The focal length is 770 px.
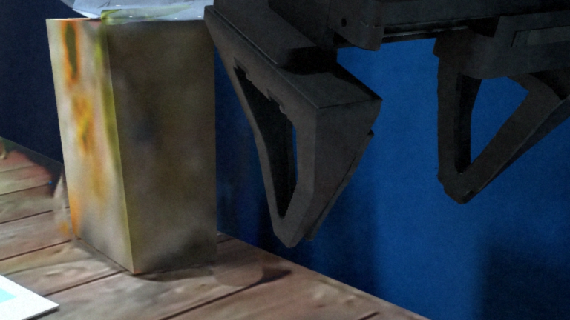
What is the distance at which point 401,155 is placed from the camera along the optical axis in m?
0.412

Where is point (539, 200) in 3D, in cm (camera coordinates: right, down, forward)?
(11.4, 1.8, 34.2)

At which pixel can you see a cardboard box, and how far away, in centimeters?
(119, 122), 41.6 centimeters

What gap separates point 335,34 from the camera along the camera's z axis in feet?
0.702

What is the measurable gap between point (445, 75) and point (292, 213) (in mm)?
90

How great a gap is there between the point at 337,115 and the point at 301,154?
0.026m

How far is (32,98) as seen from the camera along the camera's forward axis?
2.698 ft

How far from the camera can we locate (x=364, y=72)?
0.444 metres

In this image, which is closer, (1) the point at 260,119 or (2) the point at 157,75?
(1) the point at 260,119

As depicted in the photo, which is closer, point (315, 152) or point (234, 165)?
point (315, 152)

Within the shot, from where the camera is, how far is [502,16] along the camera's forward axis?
0.210 metres

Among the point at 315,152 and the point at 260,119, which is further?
the point at 260,119

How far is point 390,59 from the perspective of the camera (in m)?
0.424

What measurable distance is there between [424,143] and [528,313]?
0.103 meters

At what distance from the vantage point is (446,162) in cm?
30.1

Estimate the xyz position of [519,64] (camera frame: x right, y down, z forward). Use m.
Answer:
(0.069, -0.028, 0.224)

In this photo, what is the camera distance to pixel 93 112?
436 millimetres

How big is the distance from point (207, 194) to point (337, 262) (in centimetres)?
8.6
